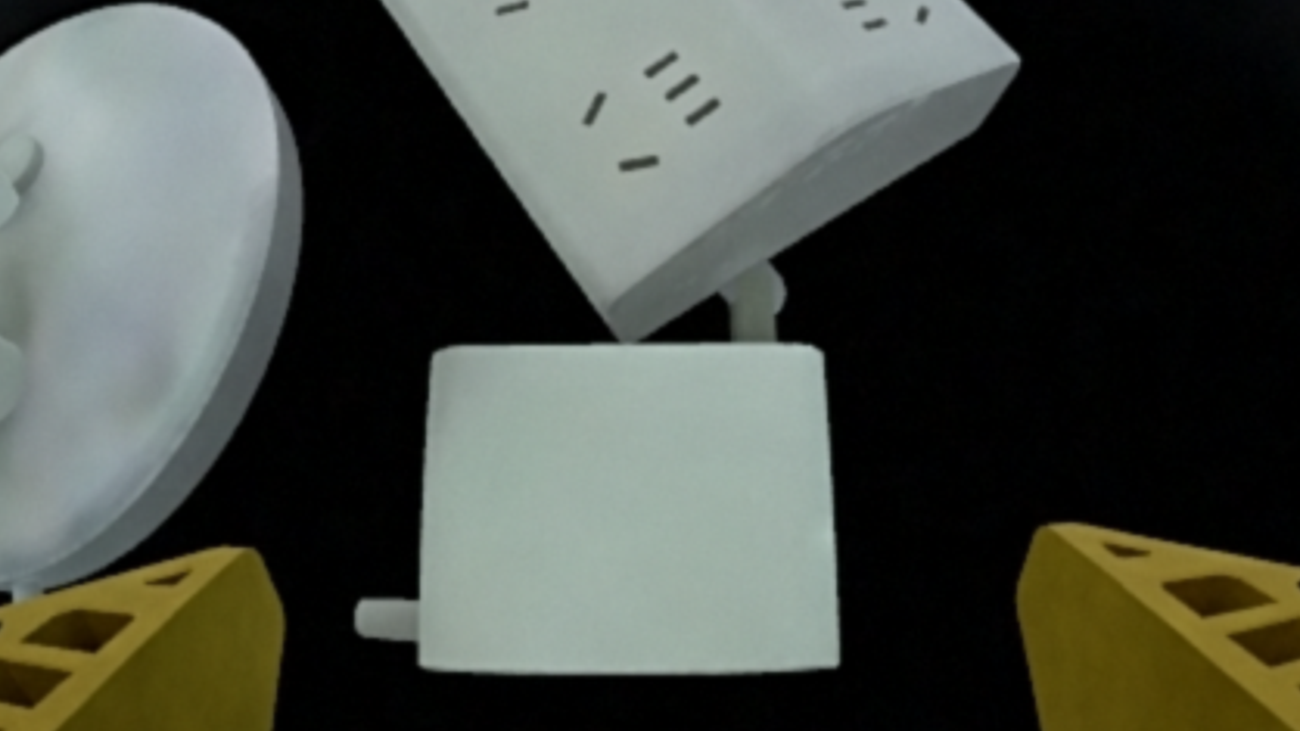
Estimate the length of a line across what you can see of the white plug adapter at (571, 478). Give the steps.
Actual span: about 6.3 cm
Opposite edges: (423, 485), (829, 468)
Span in pixels = sqrt((829 - 423)^2 + (485 - 468)^2) = 406 px
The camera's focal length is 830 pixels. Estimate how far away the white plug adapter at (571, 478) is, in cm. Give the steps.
Depth = focal length * actual span / span in pixels = 830 * 6.3 / 406 = 12.9 cm
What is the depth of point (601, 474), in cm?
12.3
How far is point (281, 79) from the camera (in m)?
0.18
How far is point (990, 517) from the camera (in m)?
0.15
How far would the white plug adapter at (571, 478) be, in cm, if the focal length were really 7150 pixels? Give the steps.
Depth = focal length * actual span / span in pixels = 7150 * 6.3 / 406 = 110.9 cm
